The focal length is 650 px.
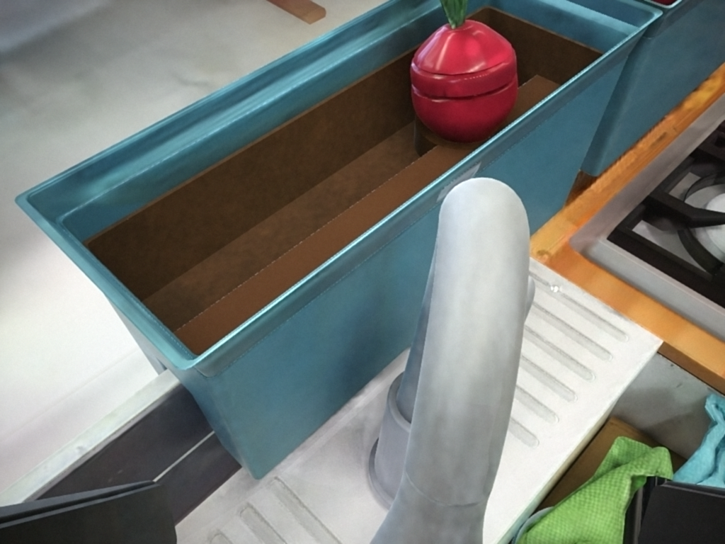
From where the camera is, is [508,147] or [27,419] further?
[27,419]

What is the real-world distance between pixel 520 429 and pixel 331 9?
161.5cm

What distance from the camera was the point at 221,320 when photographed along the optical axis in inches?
9.51

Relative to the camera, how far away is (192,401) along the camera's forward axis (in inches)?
10.35

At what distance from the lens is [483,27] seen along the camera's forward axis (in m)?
0.284

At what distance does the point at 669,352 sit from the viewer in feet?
1.247

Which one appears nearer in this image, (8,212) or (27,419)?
(27,419)

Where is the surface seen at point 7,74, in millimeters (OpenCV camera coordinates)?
(-862, -481, 1567)

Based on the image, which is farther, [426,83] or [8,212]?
[8,212]

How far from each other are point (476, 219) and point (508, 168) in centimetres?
14.3

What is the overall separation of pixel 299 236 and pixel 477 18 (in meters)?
0.158

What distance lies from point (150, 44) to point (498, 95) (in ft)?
5.133

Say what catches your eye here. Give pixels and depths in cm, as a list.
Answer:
- gray faucet [482, 328]: 12.6 cm
- red radish plant [470, 100]: 28.4 cm

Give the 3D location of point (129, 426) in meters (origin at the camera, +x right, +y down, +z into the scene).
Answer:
(-0.087, 0.058, 0.241)

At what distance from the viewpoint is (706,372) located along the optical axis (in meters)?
0.368

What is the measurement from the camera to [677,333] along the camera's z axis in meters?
0.381

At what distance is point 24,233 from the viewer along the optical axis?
1.227 metres

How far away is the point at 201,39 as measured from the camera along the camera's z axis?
5.432ft
